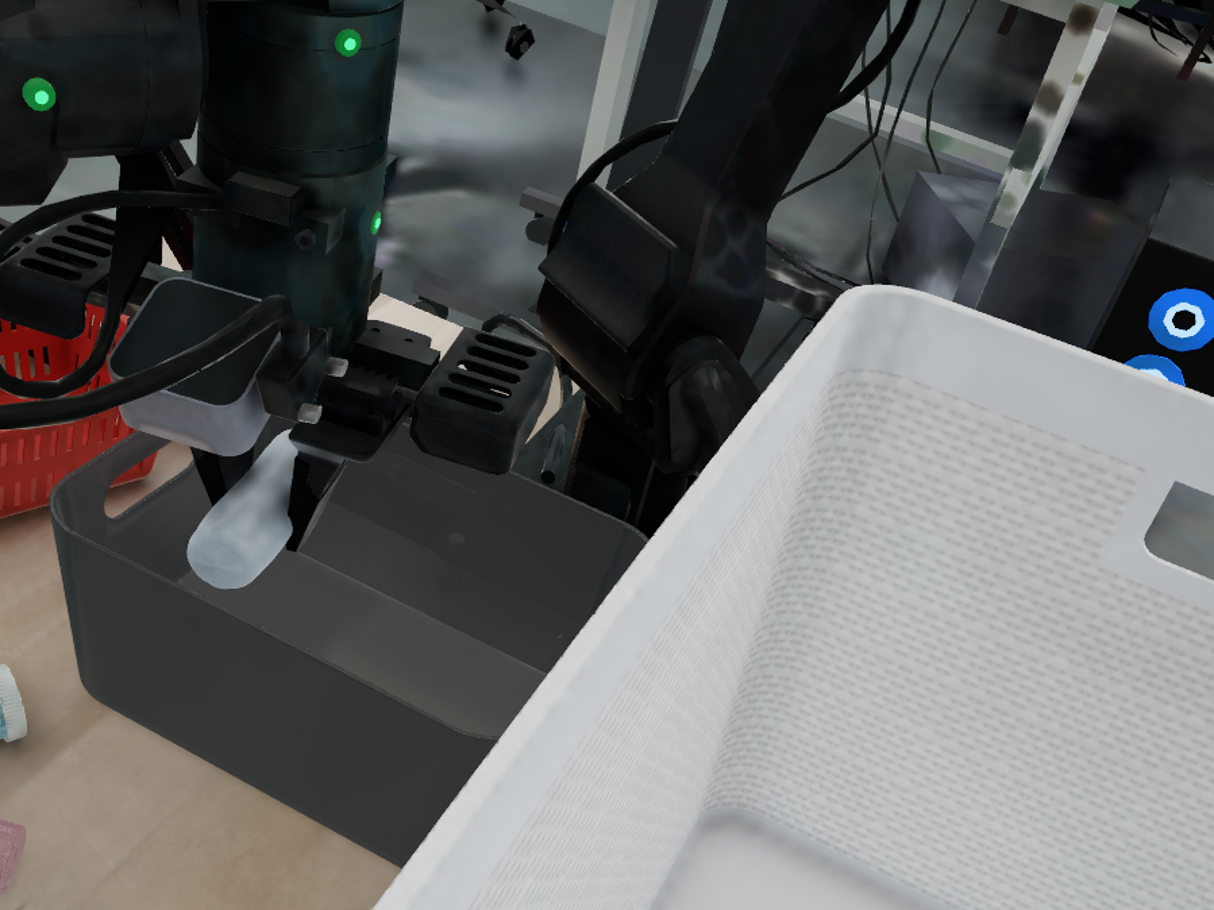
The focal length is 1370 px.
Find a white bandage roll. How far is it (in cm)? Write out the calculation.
Pixel: (247, 539)
Edges: (229, 489), (287, 541)
Apparent size = sqrt((287 - 229)^2 + (541 - 489)^2) = 78 px
Physical size ≈ 2.8 cm
Depth = focal length * physical size / apparent size = 1370 * 2.8 / 78 = 49.2 cm
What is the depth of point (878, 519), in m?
0.447
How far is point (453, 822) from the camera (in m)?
0.215
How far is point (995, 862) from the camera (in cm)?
48.2
